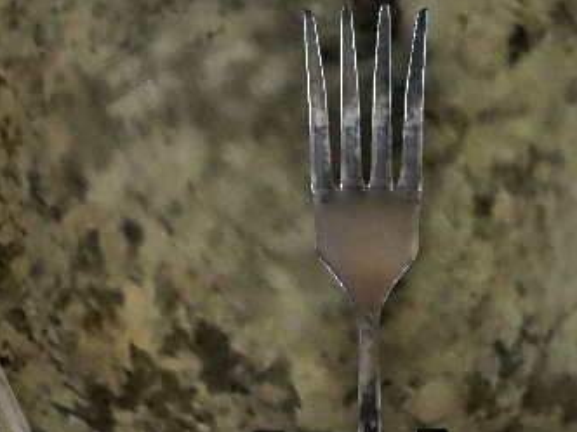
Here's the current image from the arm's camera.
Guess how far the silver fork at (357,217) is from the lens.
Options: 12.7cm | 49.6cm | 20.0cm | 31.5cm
12.7cm

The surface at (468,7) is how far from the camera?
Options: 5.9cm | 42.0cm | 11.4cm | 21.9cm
11.4cm

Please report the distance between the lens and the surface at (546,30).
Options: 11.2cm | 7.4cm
11.2cm

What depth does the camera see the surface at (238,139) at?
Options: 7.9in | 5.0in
5.0in

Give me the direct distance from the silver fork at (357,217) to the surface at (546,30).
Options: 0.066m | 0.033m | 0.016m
0.066m

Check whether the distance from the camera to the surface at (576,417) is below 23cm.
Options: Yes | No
Yes

